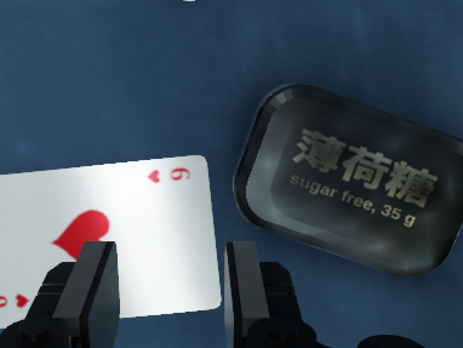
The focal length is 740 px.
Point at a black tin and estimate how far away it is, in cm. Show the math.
Position in the image: (354, 186)
Opposite edges: (329, 253), (381, 109)
Size in pixels = sqrt((381 - 329)**2 + (253 - 109)**2) = 153 px
Real size ~ 4.8 cm
Distance from the camera = focal length * real size / size in pixels = 740 * 4.8 / 153 = 23.2 cm
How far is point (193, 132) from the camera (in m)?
0.256
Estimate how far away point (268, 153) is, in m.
0.232
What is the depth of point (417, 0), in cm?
24.6
